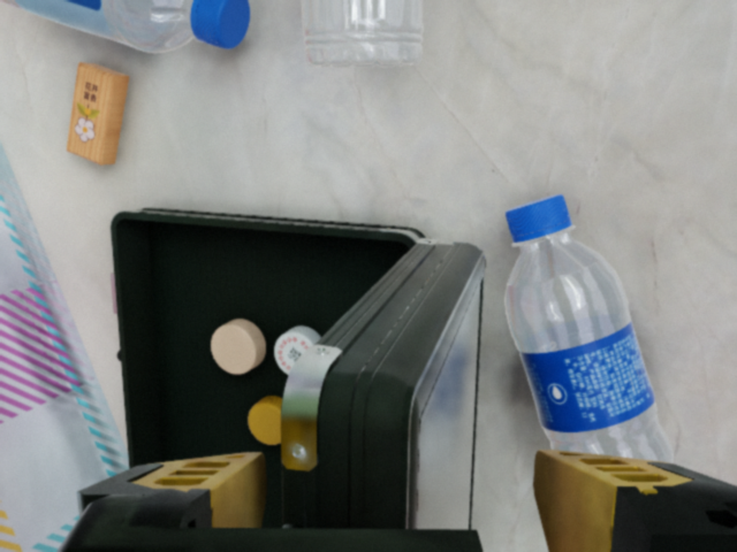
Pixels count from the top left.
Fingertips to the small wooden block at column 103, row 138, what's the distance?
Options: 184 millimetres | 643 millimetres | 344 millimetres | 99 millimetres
344 millimetres
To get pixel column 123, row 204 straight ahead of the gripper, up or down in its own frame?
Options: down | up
up
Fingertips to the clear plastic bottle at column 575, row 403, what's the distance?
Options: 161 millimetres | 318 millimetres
161 millimetres
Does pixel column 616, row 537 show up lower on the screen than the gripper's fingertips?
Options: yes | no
yes
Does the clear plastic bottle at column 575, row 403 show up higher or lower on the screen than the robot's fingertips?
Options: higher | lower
higher
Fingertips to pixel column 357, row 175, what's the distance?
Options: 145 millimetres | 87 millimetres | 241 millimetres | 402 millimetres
241 millimetres
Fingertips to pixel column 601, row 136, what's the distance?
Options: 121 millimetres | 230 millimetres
230 millimetres
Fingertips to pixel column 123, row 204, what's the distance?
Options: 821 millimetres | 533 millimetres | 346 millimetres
346 millimetres
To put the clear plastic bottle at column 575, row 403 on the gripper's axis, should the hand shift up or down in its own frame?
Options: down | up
down
